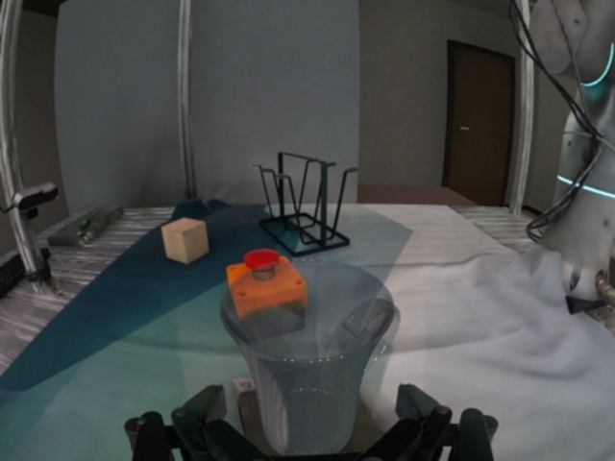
the black cup rack @ (323,224) L/R of the fingertips: right
hand lateral shift for the light wooden block: 0.218 m left
hand-cam up/down offset from the tool axis to the black cup rack @ (323,224): 0.106 m up
the spot at (171,331) horizontal offset from tool tip: 0.169 m left
Cam view up-or-down from the gripper's centerline for the clear container @ (310,341): up
the spot at (219,351) lateral offset from jaws: 0.099 m left
Tool tip up/down in camera frame to the light wooden block: up
left or right from the jaws to the spot at (469,328): right
